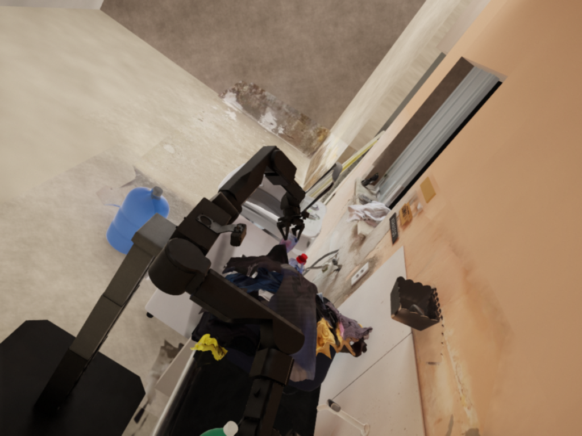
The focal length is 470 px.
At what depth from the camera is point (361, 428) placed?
1334 mm

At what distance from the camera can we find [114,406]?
196.9cm

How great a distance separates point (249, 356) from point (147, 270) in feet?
1.47

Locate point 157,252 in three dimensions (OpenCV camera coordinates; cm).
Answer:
(-40.4, 10.4, 142.5)

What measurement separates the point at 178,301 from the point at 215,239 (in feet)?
4.58

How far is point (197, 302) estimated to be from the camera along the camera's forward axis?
51.03 inches

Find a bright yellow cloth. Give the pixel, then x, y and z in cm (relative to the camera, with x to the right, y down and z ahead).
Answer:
(213, 346), at (-25.4, 42.2, 154.7)

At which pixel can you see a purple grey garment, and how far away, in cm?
[354, 332], 169.4 cm

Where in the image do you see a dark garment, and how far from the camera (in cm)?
(290, 294), 169.5 cm

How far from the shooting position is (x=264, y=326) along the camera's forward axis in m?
1.36

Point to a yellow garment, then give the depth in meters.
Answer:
[321, 340], 1.645 meters

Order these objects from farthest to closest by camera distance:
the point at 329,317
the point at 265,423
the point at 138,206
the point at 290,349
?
1. the point at 138,206
2. the point at 329,317
3. the point at 290,349
4. the point at 265,423

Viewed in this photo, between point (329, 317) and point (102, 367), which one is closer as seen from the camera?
point (329, 317)

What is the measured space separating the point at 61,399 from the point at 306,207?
134.2 centimetres

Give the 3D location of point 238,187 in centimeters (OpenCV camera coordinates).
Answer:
(-18.9, -11.1, 169.7)

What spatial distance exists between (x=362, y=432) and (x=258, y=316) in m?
0.44

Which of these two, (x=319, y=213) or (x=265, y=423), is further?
(x=319, y=213)

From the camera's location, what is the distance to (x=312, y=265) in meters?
2.81

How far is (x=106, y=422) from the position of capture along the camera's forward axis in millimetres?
1897

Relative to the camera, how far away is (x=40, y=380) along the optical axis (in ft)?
6.13

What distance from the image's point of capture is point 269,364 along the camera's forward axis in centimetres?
127.3
